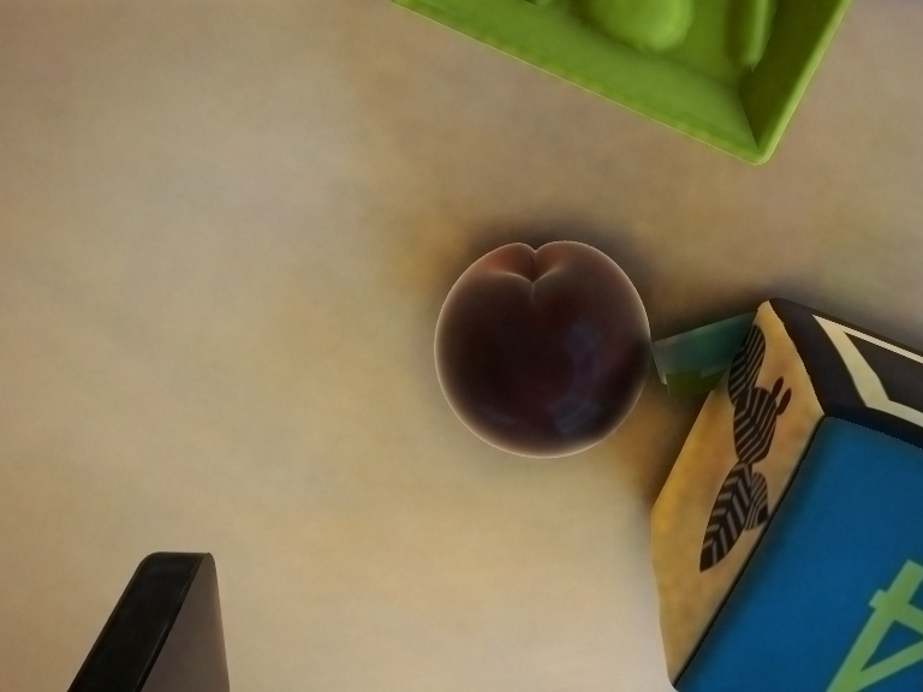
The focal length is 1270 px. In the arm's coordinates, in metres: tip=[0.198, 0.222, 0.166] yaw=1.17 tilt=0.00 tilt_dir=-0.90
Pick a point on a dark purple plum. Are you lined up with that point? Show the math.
Dark purple plum: at (566, 349)
Where the gripper would land: (560, 166)
Error right in the picture: about 0.001 m
Error up in the picture: about -0.030 m
Picture right, in the arm's axes = (cos(yaw), sin(yaw)) = (cos(1.17), sin(1.17)) = (0.390, 0.921)
Picture up, in the arm's axes = (-sin(yaw), cos(yaw)) = (-0.921, 0.390)
Move = error right * picture right + error up * picture up = 0.001 * (0.390, 0.921) + (-0.030) * (-0.921, 0.390) = (0.028, -0.011) m
New position = tip + move = (0.198, 0.222) + (0.028, -0.011) = (0.226, 0.211) m
Length of the move = sqrt(0.028^2 + (-0.011)^2) = 0.030 m
Lined up (within 0.02 m)? 0.030 >= 0.02, so no
